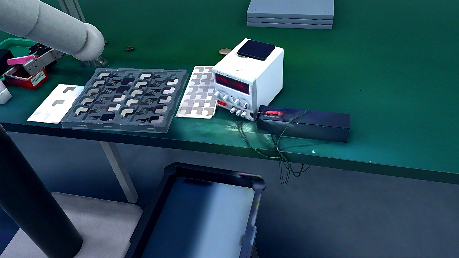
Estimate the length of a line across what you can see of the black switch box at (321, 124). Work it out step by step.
Real size ≈ 15.1 cm
Endpoints: (291, 121), (349, 128)
Apparent size = √((349 − 291)² + (128 − 121)²) = 58 px
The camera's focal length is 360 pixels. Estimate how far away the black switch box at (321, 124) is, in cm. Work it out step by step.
Distance from the camera = focal length × real size ÷ apparent size = 360 × 15.1 ÷ 58 = 93.7 cm
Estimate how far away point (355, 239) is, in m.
1.555
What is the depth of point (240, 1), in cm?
161.8
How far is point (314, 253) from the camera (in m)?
1.524
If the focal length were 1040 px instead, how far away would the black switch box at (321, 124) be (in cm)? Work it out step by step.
Distance from the camera = focal length × real size ÷ apparent size = 1040 × 15.1 ÷ 58 = 270.8 cm
